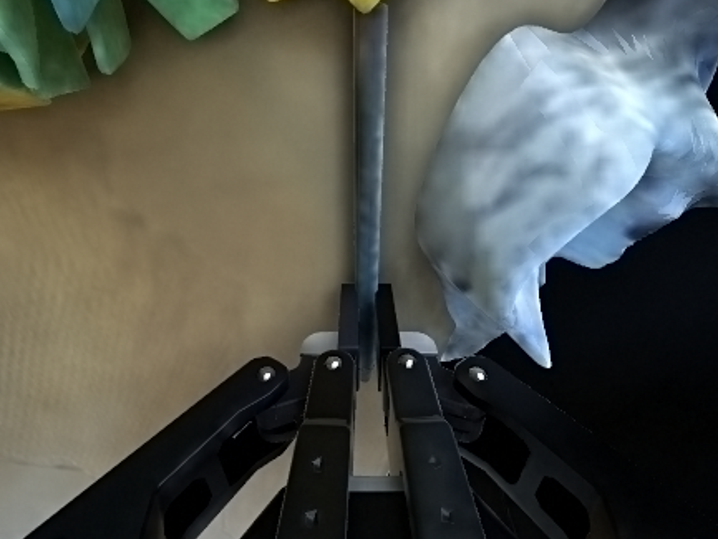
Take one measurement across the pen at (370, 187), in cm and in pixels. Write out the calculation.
Real size ≈ 13.5 cm
Edges: (370, 9), (370, 377)
Size in the image = 377 - 9 = 368 px
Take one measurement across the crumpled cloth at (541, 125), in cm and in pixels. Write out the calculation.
Real size ≈ 6.6 cm
Edges: (484, 58), (639, 240)
Size in the image = sqrt((639 - 484)^2 + (240 - 58)^2) = 239 px
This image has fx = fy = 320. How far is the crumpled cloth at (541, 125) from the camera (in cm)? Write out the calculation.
Distance from the camera = focal length * real size / size in the image = 320 * 6.6 / 239 = 8.8 cm
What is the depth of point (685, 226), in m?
0.102
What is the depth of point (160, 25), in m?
0.095
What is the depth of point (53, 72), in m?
0.081
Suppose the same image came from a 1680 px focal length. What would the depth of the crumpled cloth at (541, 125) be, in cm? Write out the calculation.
Distance from the camera = focal length * real size / size in the image = 1680 * 6.6 / 239 = 46.4 cm
